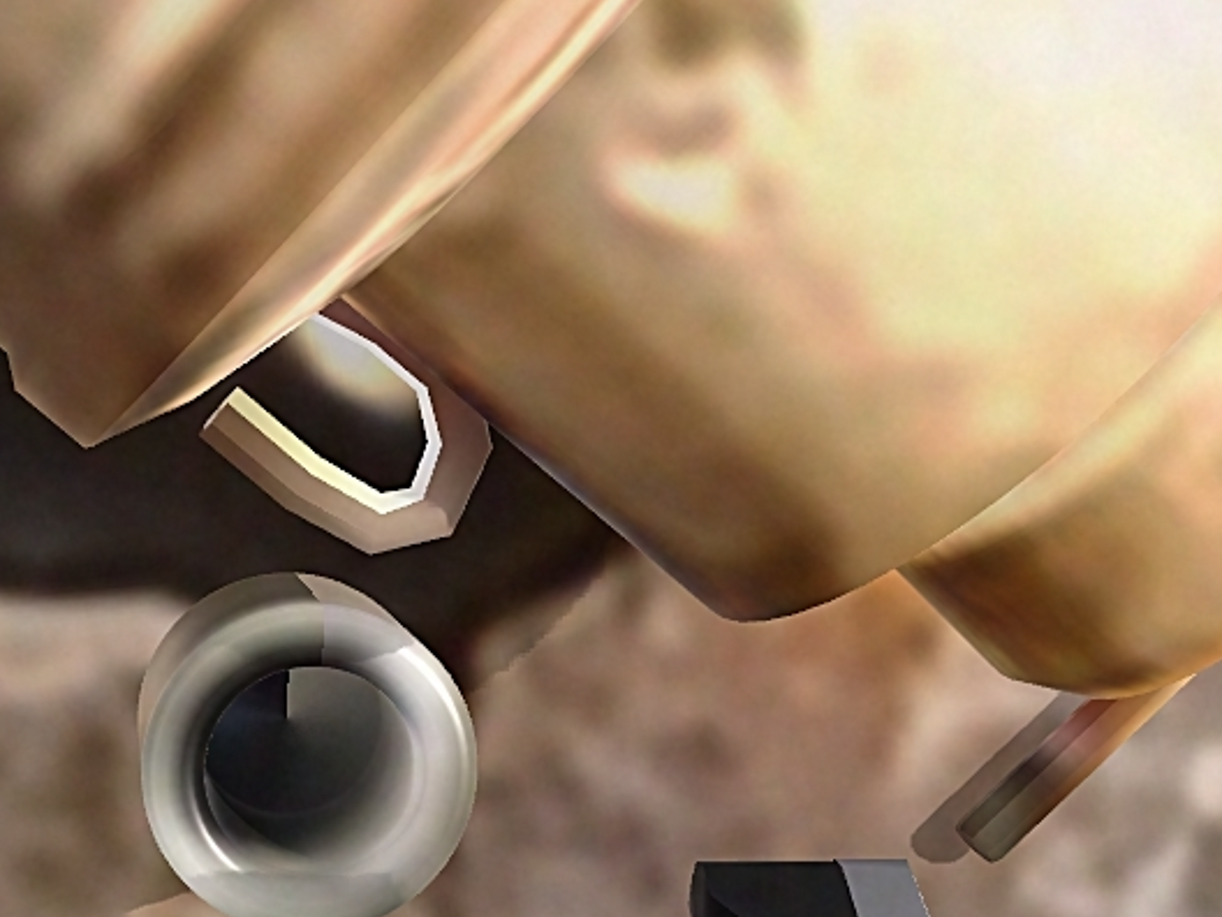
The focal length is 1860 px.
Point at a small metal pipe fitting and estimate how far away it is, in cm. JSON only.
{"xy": [241, 756], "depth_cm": 18.9}
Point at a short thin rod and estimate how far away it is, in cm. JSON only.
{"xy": [1061, 765], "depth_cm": 19.7}
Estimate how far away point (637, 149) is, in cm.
10.7
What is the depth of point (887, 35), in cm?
10.5
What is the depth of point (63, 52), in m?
0.094
